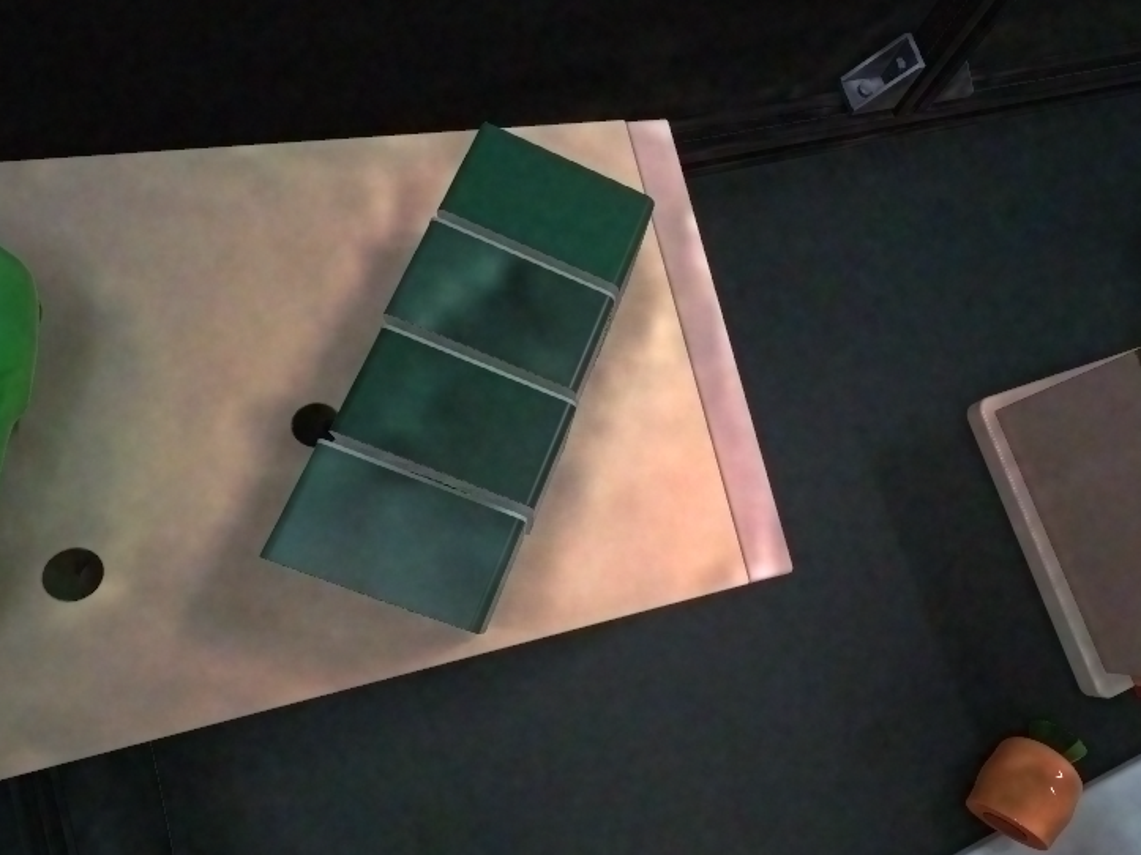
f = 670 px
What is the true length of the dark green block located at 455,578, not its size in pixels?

37 mm

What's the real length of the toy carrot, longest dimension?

50 mm

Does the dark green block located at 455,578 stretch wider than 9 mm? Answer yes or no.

yes

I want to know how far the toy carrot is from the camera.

262 mm

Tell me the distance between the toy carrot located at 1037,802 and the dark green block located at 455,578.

261 mm

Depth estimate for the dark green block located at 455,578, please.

110 mm

